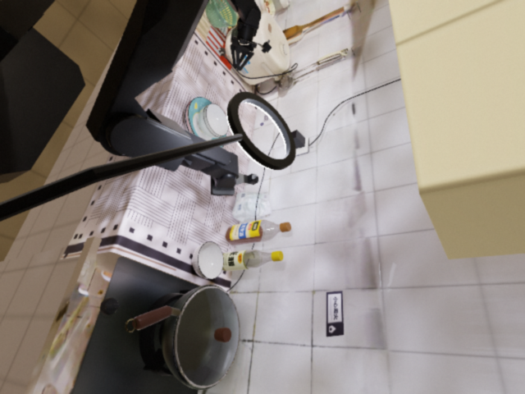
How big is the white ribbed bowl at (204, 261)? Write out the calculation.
Actual span ≈ 11.7 cm
Edges: (207, 241), (207, 278)
Span in the image = 278 - 241 = 37 px
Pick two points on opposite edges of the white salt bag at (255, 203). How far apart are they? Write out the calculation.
Actual span ≈ 14.4 cm
Edges: (233, 209), (269, 200)
Span in the image = √((269 - 233)² + (209 - 200)²) = 37 px
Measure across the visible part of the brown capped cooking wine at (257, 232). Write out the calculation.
Actual span ≈ 7.4 cm
Edges: (256, 220), (259, 242)
Span in the image = √((259 - 256)² + (242 - 220)²) = 22 px
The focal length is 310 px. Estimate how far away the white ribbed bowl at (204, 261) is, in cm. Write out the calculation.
Distance from the camera = focal length · actual span / span in the image = 310 · 11.7 / 37 = 98.0 cm
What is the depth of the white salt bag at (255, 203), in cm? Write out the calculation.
Distance from the camera = focal length · actual span / span in the image = 310 · 14.4 / 37 = 120.6 cm
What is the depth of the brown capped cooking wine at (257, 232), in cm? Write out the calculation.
Distance from the camera = focal length · actual span / span in the image = 310 · 7.4 / 22 = 104.3 cm
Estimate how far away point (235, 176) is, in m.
0.850
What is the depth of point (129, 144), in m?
0.578
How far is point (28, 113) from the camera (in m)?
1.203
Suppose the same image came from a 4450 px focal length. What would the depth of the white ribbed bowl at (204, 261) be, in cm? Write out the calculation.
Distance from the camera = focal length · actual span / span in the image = 4450 · 11.7 / 37 = 1407.2 cm
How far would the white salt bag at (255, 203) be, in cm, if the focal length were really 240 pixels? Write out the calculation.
Distance from the camera = focal length · actual span / span in the image = 240 · 14.4 / 37 = 93.4 cm
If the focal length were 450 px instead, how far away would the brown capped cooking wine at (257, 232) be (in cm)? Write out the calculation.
Distance from the camera = focal length · actual span / span in the image = 450 · 7.4 / 22 = 151.4 cm
